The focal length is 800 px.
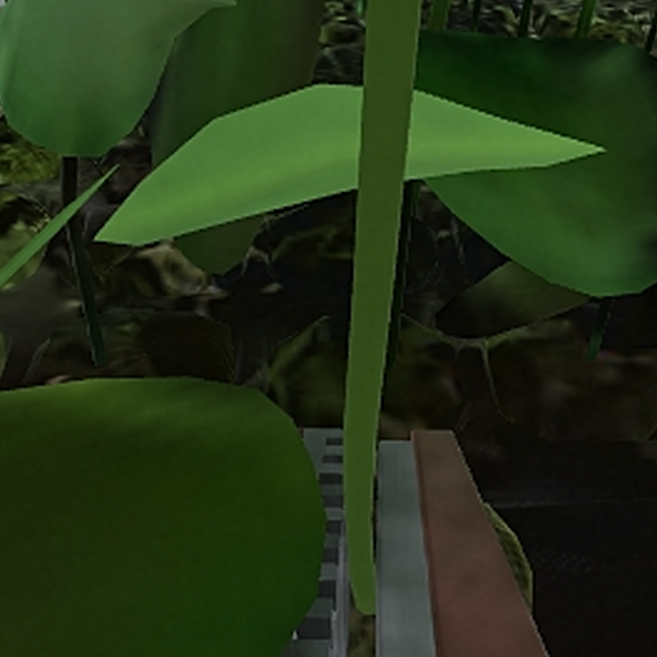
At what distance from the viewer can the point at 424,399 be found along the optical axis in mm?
144

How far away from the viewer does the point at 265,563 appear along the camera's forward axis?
0.036 m

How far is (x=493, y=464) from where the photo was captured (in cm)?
13.2

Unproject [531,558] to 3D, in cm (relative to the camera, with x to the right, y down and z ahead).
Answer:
(3.1, 3.6, 11.7)

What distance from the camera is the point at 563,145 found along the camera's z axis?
47 mm

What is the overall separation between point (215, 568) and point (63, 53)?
0.122 feet

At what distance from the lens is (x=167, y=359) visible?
0.489 feet

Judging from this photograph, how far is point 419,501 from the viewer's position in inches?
2.30

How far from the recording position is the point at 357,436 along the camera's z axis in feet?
0.170

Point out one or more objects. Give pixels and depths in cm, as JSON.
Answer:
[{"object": "seedling", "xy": [73, 620], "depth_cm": 3.3}]

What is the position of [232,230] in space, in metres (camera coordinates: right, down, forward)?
(-0.008, -0.008, 0.071)

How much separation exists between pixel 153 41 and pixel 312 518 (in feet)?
0.112

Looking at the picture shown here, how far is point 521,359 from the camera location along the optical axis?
5.92 inches
